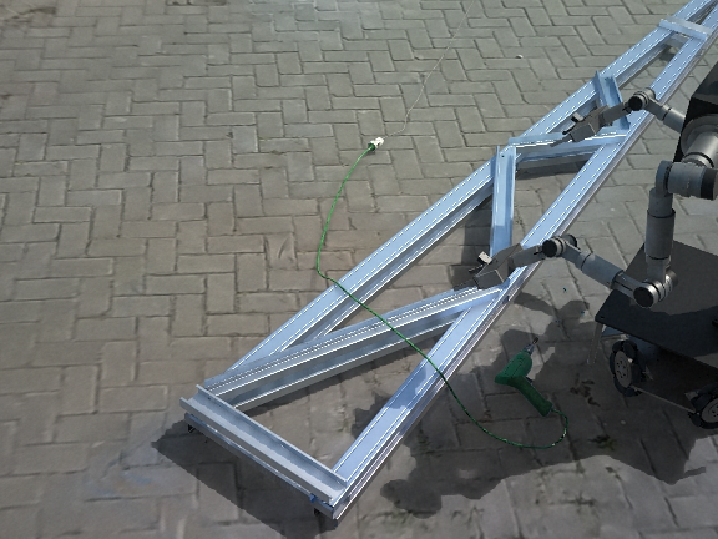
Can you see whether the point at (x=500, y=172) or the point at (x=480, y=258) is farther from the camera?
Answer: point at (x=500, y=172)
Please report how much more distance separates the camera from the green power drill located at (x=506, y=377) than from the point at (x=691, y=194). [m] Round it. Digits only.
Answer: 0.7
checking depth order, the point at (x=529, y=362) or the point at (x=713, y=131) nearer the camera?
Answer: point at (x=713, y=131)
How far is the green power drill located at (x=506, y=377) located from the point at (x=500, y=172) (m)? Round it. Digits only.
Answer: 1.0
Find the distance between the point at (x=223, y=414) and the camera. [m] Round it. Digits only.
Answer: 2.9
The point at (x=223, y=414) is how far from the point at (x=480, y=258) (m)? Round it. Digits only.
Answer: 0.8
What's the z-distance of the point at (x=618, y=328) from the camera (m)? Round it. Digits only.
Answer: 2.9
